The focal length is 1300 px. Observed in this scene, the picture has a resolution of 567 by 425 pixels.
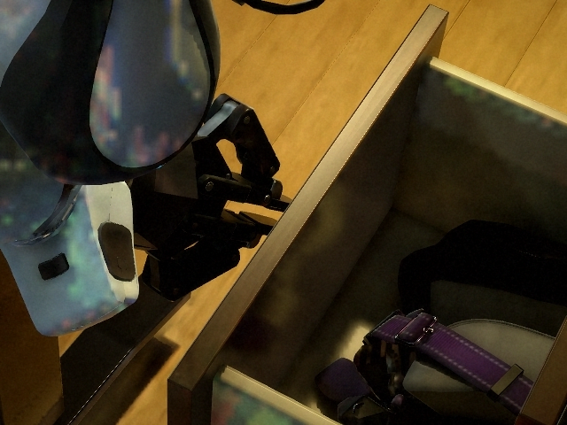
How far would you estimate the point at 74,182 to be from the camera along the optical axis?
1.876ft

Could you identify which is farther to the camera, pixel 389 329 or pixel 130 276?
pixel 389 329

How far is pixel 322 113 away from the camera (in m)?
2.15

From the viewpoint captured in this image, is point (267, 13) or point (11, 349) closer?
point (11, 349)

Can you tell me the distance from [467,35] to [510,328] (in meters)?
1.50

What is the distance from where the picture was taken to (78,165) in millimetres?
549

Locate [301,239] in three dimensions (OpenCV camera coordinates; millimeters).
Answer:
(11, 16, 782)

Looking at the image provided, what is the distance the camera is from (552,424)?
561 mm

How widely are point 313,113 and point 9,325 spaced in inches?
36.30

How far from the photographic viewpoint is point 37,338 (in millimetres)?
1419

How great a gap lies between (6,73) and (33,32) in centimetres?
2.4

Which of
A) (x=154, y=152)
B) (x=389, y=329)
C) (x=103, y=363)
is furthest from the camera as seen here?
(x=103, y=363)

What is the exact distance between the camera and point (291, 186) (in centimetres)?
205.0

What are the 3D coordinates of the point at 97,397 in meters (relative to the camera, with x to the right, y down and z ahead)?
(-0.234, 0.233, 1.635)

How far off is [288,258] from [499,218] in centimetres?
25.0

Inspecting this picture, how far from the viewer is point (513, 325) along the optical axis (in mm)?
859

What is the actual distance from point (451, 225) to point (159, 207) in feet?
1.12

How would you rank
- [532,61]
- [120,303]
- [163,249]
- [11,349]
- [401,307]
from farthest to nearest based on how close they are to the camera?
[532,61] → [11,349] → [401,307] → [163,249] → [120,303]

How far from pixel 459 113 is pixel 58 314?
1.158 ft

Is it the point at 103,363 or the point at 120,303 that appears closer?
the point at 120,303

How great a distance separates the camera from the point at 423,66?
2.934 ft

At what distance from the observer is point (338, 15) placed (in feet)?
7.55

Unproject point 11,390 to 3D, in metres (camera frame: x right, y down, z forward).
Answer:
(-0.298, 0.195, 1.424)
